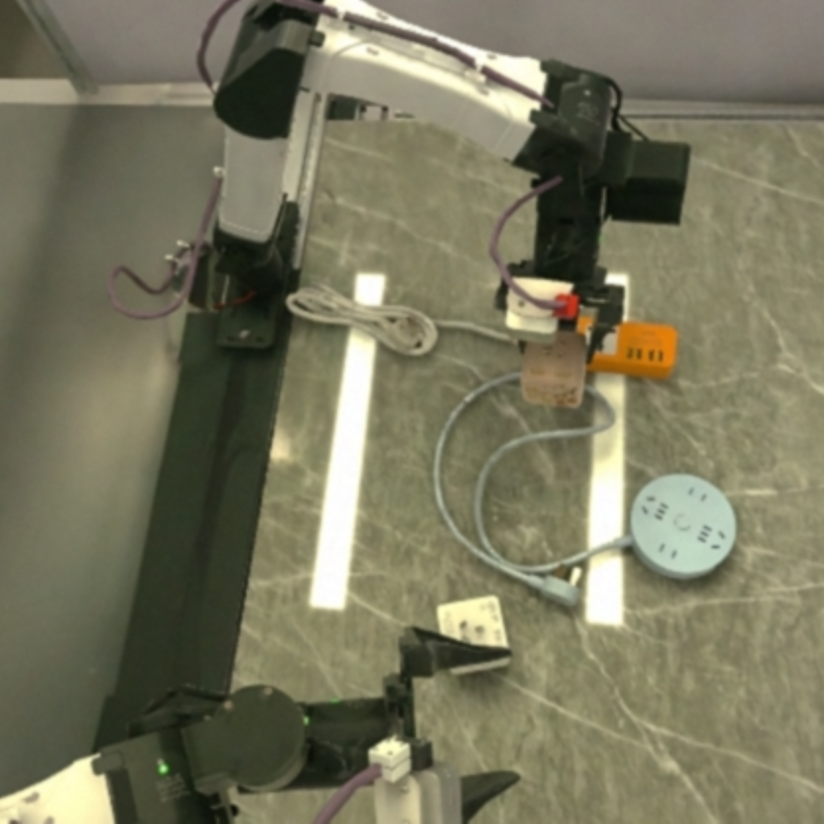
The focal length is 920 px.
Tell me if the light blue round power socket at (671, 519) is wider than 80 mm. Yes or no?
Answer: Yes
How far off is the light blue round power socket at (671, 519) from whoever took this picture?
Answer: Around 915 mm
